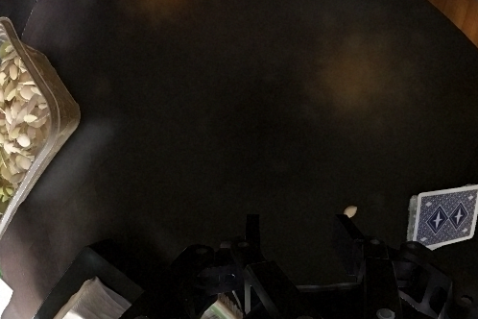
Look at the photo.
**Tell me the sideways offset of the surface at (x=9, y=56) relative to the end effector.
[A] left by 0.235 m
[B] right by 0.235 m**
[A] left by 0.235 m

**For the next grasp on the surface at (x=240, y=315), shift left or shift right?
[A] left
[B] right**
[A] left

**Advance the TCP 0.03 m along its approach direction: would it remain short of the surface at (x=240, y=315)?
[A] No
[B] Yes**
[B] Yes

